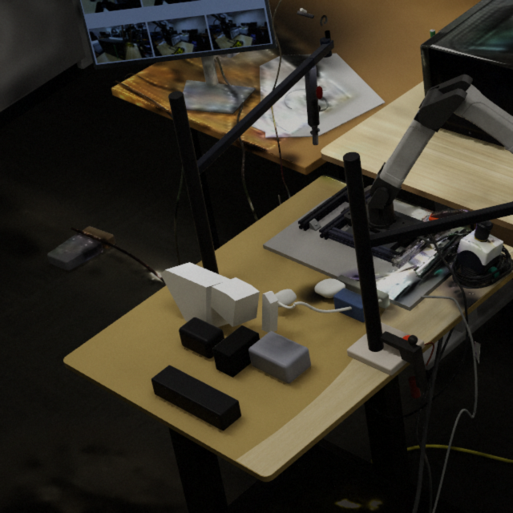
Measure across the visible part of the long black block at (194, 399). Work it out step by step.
True span: about 7.3 cm
Endpoints: (188, 412), (204, 382)
Apparent span = sqrt((204 - 188)^2 + (412 - 382)^2) = 34 px
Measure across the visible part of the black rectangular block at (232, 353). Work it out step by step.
True span: about 12.2 cm
Endpoints: (216, 367), (258, 334)
Apparent span = sqrt((258 - 216)^2 + (367 - 334)^2) = 53 px
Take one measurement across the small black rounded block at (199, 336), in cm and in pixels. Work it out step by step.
True span: about 7.3 cm
Endpoints: (193, 350), (207, 322)
Apparent span = sqrt((207 - 193)^2 + (350 - 322)^2) = 31 px
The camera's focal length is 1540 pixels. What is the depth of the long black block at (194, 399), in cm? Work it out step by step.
Depth = focal length * true span / apparent span = 1540 * 7.3 / 34 = 330.6 cm
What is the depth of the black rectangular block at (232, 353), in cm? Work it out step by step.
Depth = focal length * true span / apparent span = 1540 * 12.2 / 53 = 354.5 cm
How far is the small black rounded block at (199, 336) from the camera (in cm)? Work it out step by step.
Depth = focal length * true span / apparent span = 1540 * 7.3 / 31 = 362.6 cm
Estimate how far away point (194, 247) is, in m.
5.381
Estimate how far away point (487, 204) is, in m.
3.808
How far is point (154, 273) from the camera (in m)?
5.249
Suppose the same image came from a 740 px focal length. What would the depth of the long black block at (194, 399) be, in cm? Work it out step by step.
Depth = focal length * true span / apparent span = 740 * 7.3 / 34 = 158.9 cm
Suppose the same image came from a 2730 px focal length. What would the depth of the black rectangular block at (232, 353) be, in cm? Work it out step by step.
Depth = focal length * true span / apparent span = 2730 * 12.2 / 53 = 628.4 cm
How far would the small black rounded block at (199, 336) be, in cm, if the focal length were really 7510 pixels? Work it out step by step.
Depth = focal length * true span / apparent span = 7510 * 7.3 / 31 = 1768.5 cm
